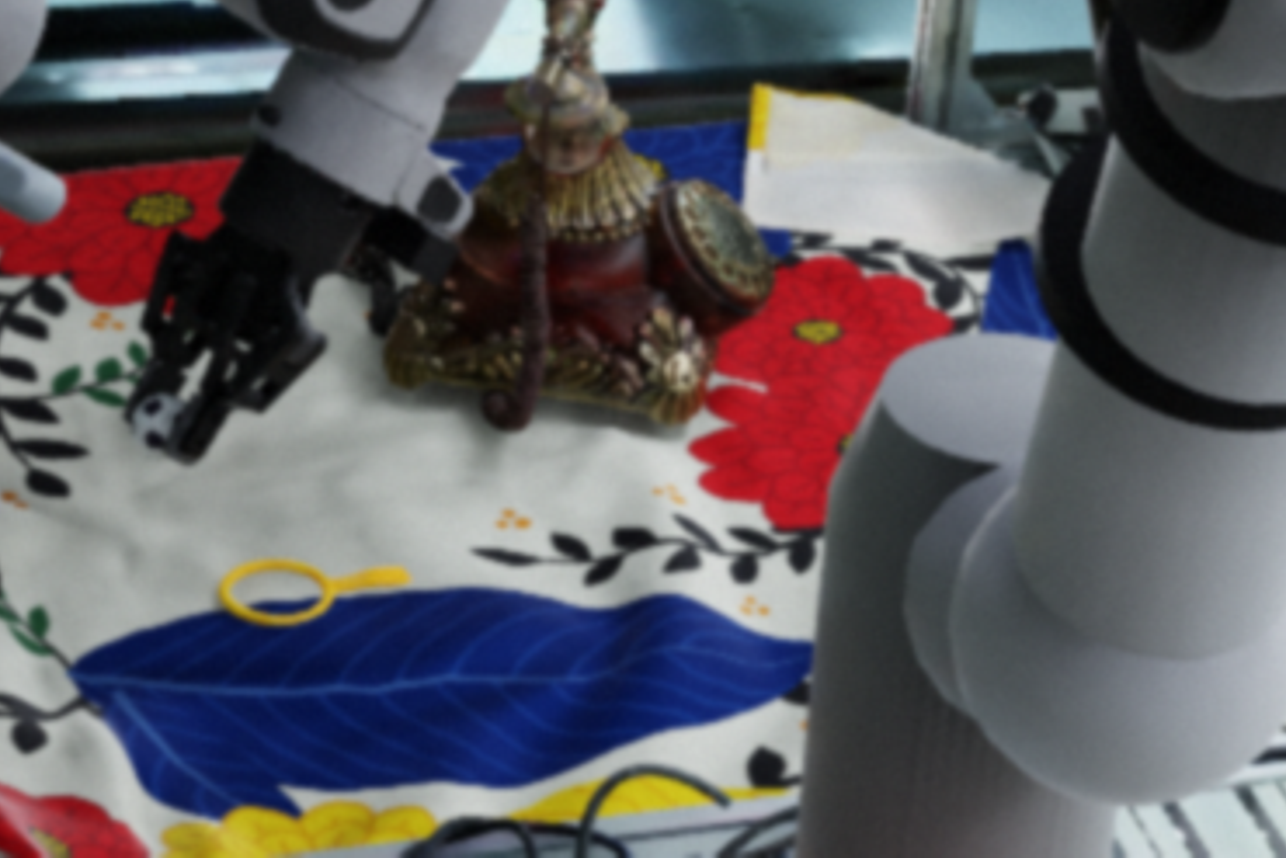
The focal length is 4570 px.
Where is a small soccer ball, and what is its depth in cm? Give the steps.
Position in the image: (154, 429)
Edge pixels: (146, 457), (163, 393)
Size in the image = sqrt((163 - 146)**2 + (457 - 393)**2) = 66 px
Physical size ~ 3.5 cm
Distance from the camera = focal length * physical size / size in the image = 4570 * 3.5 / 66 = 242.3 cm
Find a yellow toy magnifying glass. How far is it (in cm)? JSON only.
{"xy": [283, 564], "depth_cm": 246.4}
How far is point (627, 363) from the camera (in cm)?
259.4
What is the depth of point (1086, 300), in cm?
157.1
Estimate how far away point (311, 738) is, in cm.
233.4
